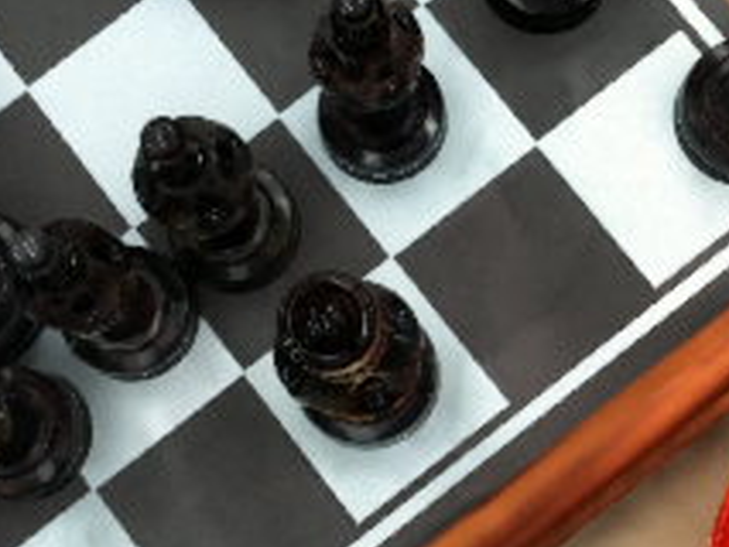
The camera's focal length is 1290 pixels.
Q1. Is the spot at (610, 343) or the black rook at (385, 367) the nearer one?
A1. the black rook at (385, 367)

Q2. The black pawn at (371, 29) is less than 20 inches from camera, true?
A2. yes

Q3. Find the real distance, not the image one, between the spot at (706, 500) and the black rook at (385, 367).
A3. 4.1 inches

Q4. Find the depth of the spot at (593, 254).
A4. 10.7 inches

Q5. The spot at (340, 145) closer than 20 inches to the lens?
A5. yes

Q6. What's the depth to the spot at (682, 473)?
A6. 11.1 inches

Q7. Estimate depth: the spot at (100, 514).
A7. 10.6 inches

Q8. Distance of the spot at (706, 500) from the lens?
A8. 11.0 inches

